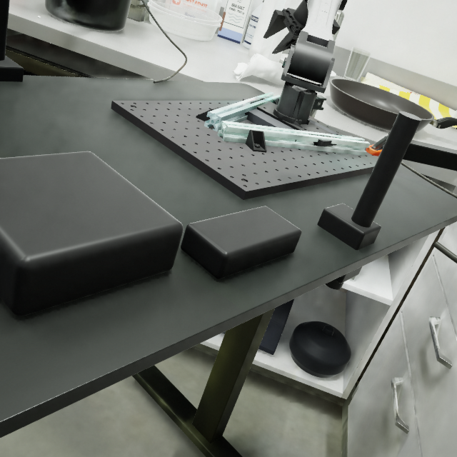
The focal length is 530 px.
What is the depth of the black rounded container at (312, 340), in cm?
167.4
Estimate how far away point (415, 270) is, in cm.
145.1
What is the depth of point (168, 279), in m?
0.494
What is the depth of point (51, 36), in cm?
137.3
